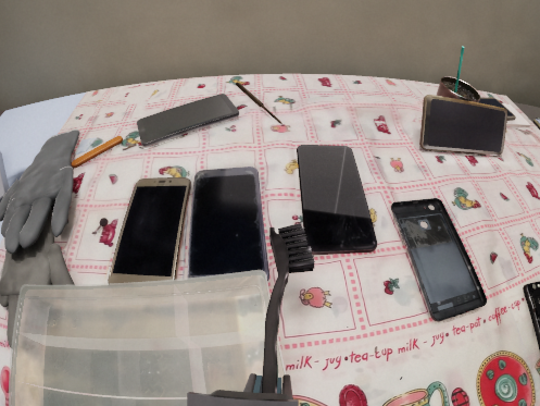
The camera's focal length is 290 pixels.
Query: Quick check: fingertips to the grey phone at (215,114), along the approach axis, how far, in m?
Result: Approx. 0.271 meters.
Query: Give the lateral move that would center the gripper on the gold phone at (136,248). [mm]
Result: Left by 149 millimeters.
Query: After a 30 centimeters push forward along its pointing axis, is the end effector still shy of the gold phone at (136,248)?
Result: No.
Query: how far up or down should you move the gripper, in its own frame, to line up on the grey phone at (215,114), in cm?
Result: Up by 24.9 centimeters.
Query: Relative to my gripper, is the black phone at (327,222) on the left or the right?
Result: Right.
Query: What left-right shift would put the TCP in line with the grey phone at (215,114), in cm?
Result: Left by 10.4 centimeters.
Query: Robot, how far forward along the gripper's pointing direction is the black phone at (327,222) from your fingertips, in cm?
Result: Approx. 16.5 centimeters.
